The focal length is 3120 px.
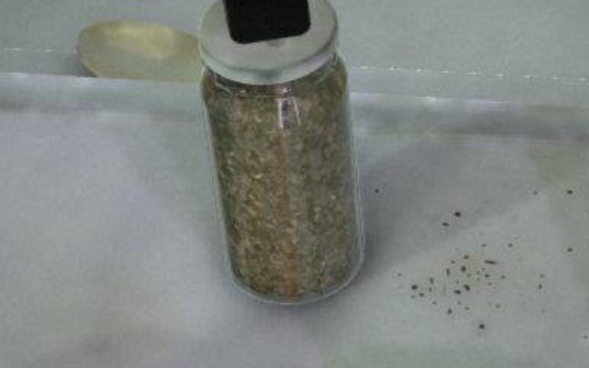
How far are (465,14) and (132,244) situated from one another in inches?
8.75

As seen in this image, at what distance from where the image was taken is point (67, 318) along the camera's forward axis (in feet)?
3.02

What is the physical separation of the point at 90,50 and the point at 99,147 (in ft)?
0.33

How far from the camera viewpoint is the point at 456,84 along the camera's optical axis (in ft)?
3.45

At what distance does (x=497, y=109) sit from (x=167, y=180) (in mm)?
106

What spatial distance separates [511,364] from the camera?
2.928 ft

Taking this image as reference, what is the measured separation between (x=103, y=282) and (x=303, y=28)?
0.14m

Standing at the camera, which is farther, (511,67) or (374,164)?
(511,67)

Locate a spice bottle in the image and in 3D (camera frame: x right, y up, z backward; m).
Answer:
(317,238), at (0.007, -0.016, -0.901)

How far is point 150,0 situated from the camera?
1.14 m

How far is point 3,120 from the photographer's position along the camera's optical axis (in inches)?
39.03

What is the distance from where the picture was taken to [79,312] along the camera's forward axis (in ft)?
3.03

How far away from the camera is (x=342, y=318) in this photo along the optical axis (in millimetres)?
912

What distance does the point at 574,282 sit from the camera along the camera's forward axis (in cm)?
91.5

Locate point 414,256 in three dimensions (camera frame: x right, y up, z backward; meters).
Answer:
(0.036, -0.022, -0.929)

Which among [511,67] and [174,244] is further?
[511,67]

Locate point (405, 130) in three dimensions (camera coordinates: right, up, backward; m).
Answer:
(0.035, 0.017, -0.973)
